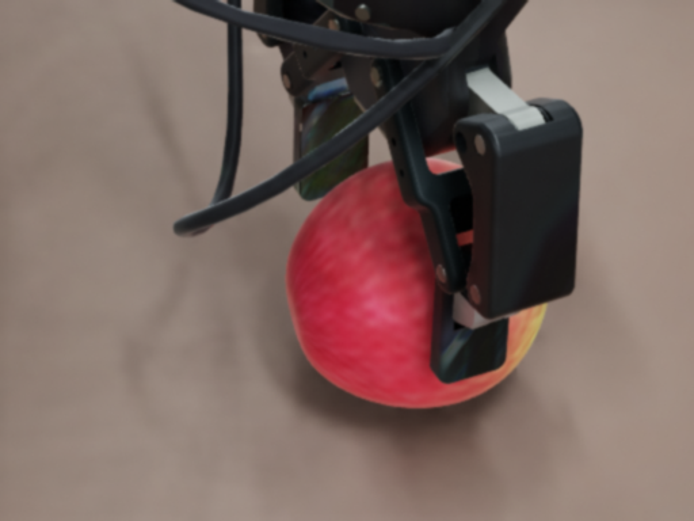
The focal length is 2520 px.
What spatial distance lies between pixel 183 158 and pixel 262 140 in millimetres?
29

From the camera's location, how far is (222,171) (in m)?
0.775

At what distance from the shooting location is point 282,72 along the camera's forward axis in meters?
0.761

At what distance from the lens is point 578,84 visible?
0.906m

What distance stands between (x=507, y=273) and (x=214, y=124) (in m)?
0.239

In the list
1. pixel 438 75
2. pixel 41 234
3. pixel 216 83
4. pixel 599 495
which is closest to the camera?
pixel 438 75

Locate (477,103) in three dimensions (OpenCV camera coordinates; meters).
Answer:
(0.034, -0.041, 0.663)

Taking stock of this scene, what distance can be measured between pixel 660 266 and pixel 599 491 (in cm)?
11.0

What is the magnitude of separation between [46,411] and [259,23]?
199mm

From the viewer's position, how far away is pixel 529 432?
761 mm

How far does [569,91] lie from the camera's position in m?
0.902

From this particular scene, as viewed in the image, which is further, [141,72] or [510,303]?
[141,72]

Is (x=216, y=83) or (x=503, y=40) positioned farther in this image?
(x=216, y=83)

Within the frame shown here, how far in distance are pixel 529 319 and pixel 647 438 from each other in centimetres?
5.5

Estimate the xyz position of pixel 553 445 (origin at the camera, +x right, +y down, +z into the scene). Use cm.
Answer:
(6.2, 5.6, 75.6)

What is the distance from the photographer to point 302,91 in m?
0.755

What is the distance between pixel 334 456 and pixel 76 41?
0.239 metres

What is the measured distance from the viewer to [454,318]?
70.5 cm

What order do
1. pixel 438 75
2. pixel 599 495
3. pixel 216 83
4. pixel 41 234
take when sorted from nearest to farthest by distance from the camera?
pixel 438 75 < pixel 599 495 < pixel 41 234 < pixel 216 83

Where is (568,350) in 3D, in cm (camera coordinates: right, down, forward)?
(7.0, 2.8, 79.1)

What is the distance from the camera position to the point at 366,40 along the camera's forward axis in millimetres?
627

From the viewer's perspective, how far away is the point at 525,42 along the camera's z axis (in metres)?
0.926
